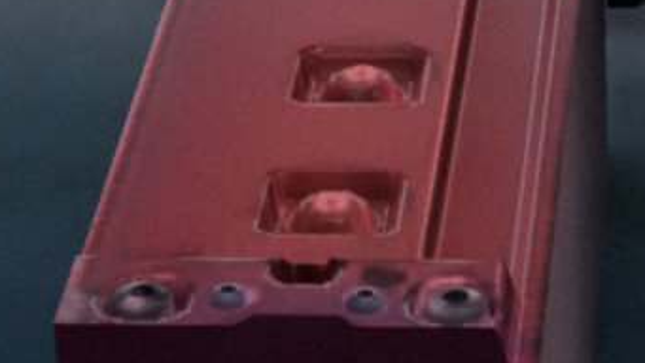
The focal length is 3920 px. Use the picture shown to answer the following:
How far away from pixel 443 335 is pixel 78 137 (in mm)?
213

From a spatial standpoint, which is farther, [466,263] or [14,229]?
[14,229]

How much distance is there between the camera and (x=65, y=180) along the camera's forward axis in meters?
0.62

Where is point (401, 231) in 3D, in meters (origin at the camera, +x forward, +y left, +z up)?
(0.457, -0.009, -0.006)

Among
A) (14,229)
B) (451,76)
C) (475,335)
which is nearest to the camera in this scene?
(475,335)

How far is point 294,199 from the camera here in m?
0.47

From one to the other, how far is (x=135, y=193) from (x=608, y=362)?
4.59 inches

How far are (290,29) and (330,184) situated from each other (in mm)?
43

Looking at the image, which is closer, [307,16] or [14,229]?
[307,16]

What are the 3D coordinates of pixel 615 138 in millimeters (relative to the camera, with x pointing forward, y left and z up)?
(628, -47, 7)

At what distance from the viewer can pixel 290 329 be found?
437mm

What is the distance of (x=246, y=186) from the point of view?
46.9cm

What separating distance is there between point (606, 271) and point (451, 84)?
10.3 cm

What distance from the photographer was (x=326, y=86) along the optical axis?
1.629 ft

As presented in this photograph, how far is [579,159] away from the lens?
525mm

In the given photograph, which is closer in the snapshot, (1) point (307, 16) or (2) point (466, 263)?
(2) point (466, 263)

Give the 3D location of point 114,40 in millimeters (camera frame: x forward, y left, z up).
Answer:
(671, 36, 24)

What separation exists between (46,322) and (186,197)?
11.9 centimetres

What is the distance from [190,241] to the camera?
457mm

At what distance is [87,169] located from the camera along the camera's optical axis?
0.63 metres

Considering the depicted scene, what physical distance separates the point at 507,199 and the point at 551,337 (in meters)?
0.02

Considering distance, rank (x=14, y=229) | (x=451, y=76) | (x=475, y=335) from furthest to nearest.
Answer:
1. (x=14, y=229)
2. (x=451, y=76)
3. (x=475, y=335)

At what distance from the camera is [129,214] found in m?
0.46
